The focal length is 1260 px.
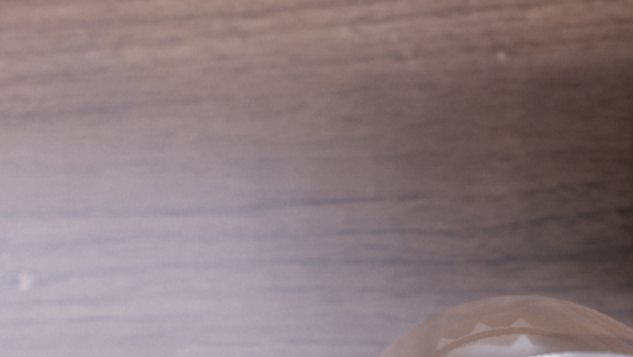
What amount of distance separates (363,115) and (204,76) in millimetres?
34

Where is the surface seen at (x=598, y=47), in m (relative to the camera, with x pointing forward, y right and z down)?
(0.256, 0.058, -0.027)

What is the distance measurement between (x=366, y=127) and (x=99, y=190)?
0.06 meters

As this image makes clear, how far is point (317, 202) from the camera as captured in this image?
25.9cm

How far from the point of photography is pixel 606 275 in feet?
0.84

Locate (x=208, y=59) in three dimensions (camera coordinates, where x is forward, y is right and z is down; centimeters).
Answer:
(25.9, -2.2, -2.4)

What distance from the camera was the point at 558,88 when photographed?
25.6cm

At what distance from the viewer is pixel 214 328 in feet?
0.86

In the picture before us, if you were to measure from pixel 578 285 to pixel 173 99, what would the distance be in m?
0.09

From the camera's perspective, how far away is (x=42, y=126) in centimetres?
26.1

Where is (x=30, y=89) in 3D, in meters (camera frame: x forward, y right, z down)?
(0.261, -0.059, -0.018)

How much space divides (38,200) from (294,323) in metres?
0.06

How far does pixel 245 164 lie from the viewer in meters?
0.26

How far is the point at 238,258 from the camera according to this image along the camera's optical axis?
26.0cm

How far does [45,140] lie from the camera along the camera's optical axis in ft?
0.86

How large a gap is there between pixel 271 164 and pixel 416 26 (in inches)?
1.61

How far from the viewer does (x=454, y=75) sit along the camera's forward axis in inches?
10.13

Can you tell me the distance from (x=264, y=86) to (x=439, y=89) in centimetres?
3.6
